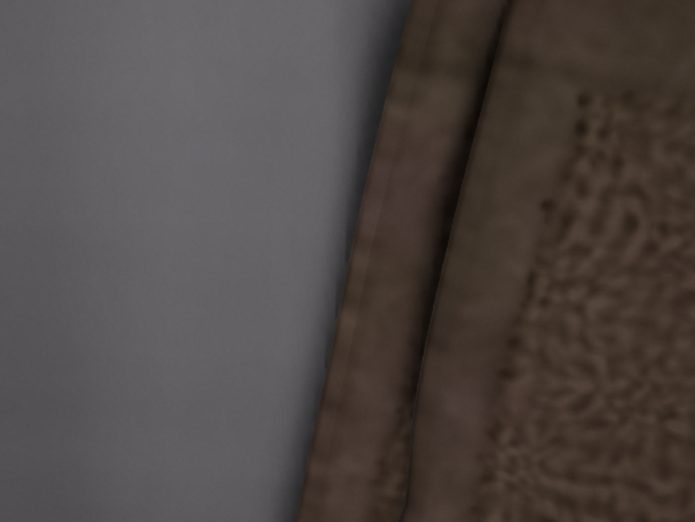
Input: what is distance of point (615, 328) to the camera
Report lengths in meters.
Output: roughly 0.117 m
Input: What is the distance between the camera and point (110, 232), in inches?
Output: roughly 4.9 in
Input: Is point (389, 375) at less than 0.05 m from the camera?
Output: no
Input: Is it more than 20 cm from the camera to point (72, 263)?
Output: no
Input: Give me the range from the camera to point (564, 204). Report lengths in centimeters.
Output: roughly 11.4 cm
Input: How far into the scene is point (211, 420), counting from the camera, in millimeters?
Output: roughly 128 mm
